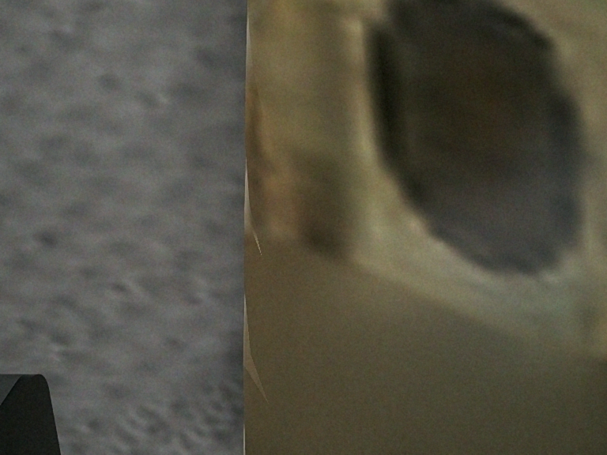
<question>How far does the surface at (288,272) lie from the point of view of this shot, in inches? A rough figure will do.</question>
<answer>Roughly 3 in.</answer>
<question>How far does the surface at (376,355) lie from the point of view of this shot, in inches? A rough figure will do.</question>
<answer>Roughly 3 in.</answer>
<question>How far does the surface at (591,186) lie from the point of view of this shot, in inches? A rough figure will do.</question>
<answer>Roughly 3 in.</answer>
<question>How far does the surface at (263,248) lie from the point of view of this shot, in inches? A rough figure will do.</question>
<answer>Roughly 3 in.</answer>
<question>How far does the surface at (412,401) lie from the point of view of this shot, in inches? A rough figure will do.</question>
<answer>Roughly 3 in.</answer>
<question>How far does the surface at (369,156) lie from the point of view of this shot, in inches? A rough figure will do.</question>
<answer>Roughly 3 in.</answer>
